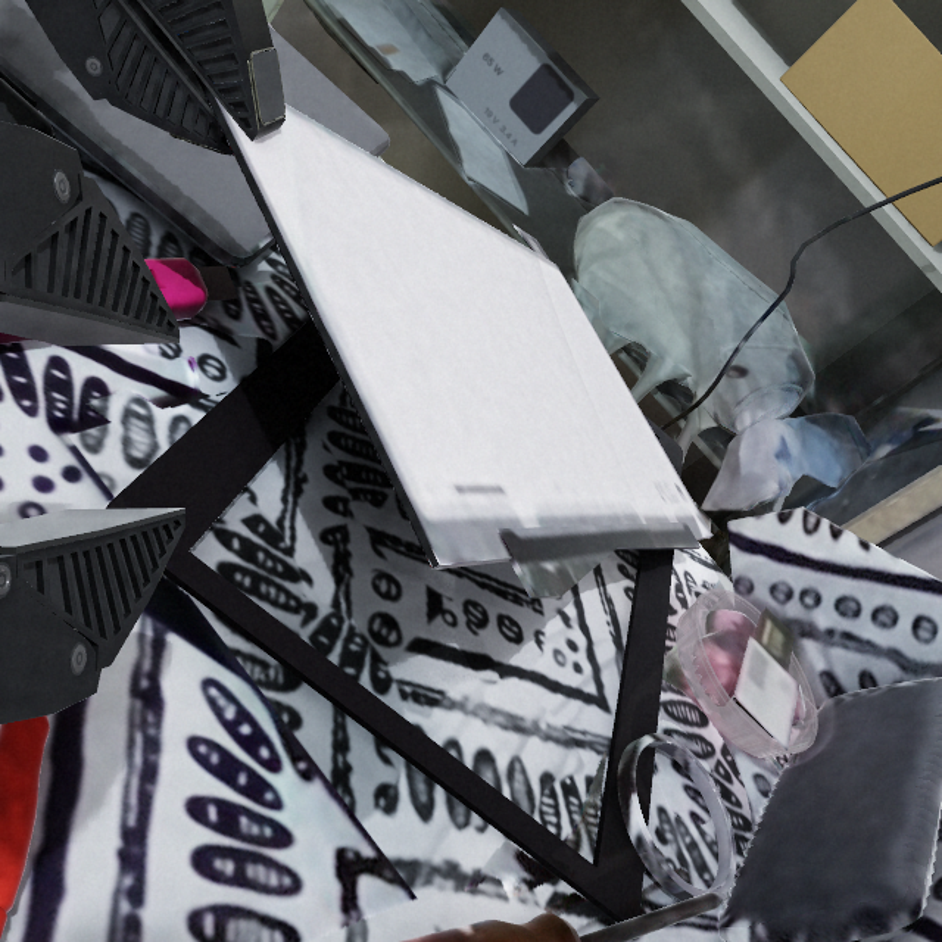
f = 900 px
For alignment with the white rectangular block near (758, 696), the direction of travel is right.
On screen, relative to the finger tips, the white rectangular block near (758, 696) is lower.
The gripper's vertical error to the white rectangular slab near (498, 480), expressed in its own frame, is 1.8 centimeters down.
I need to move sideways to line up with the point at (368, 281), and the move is 3.6 centimeters right.
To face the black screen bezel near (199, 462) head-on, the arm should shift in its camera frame down.
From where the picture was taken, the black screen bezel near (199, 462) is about 31.1 centimeters away.
